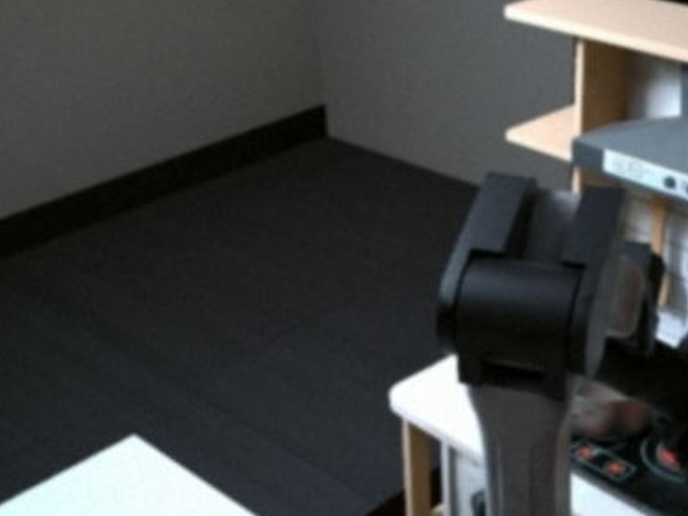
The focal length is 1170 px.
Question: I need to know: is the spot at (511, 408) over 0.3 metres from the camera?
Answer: Yep

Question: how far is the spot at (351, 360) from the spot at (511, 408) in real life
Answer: 1.74 metres

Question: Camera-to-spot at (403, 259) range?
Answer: 2.83 metres

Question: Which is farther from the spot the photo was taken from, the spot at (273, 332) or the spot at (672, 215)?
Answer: The spot at (273, 332)

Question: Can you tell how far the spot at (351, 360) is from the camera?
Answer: 2.43 metres

